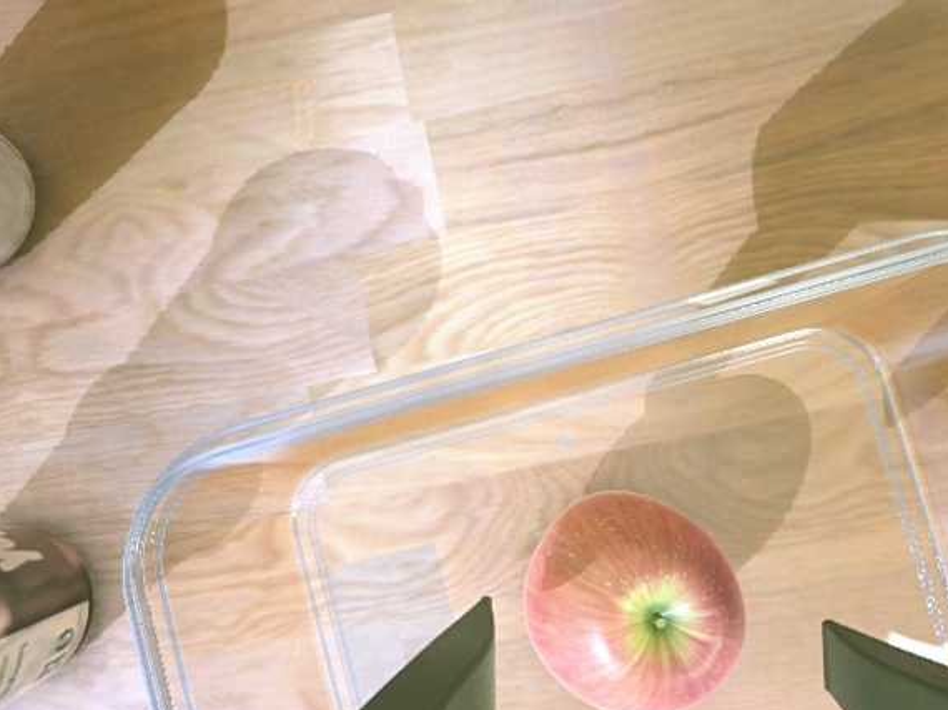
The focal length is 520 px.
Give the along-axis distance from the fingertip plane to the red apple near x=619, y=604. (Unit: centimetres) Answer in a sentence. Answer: In the pointing direction, the distance still to close between the jaws and the red apple near x=619, y=604 is 0.9 cm.
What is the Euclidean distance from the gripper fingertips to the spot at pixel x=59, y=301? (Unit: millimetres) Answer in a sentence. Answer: The straight-line distance between the gripper tips and the spot at pixel x=59, y=301 is 274 mm.
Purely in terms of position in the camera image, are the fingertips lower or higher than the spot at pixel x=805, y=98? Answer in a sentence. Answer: The fingertips are lower in the camera image.
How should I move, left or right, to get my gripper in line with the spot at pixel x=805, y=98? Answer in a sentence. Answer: In the photo, the spot at pixel x=805, y=98 is found to the right of the gripper.
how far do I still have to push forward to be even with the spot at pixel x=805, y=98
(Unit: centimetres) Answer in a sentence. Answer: Along the gripper's pointing direction, the spot at pixel x=805, y=98 lies ahead of the fingertips by 7.7 cm.
